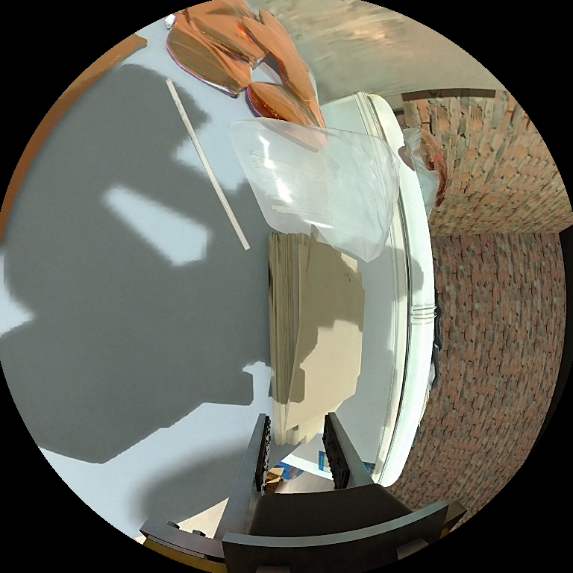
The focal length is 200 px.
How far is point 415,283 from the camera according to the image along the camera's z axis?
30.5 centimetres

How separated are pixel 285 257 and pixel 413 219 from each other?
27.8cm

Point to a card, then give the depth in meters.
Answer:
[325,335], 0.180 meters

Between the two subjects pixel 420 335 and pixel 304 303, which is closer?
pixel 304 303

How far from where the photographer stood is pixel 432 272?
0.303 m

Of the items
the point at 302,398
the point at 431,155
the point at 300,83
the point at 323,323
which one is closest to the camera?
the point at 302,398

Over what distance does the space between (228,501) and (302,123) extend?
311 millimetres

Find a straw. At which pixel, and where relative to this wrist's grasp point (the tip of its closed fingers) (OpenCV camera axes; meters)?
(232, 217), offset (-0.043, -0.136, 0.023)

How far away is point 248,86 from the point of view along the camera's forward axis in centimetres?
12.7

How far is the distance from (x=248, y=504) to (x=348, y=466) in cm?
4.3

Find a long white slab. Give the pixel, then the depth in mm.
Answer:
[424, 346], 300 mm

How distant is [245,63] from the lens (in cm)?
12.7

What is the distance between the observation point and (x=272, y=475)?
98.0 centimetres

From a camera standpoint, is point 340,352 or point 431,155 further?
point 431,155

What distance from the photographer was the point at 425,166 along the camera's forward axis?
0.257m

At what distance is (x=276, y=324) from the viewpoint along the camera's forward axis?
0.526ft

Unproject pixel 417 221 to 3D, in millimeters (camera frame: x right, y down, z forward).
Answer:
(231, -114, 297)

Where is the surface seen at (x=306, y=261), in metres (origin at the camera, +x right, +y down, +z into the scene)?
(0.016, -0.020, 0.159)

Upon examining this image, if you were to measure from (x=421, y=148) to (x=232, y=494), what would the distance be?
0.430 meters

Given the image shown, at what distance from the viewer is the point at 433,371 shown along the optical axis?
0.315m
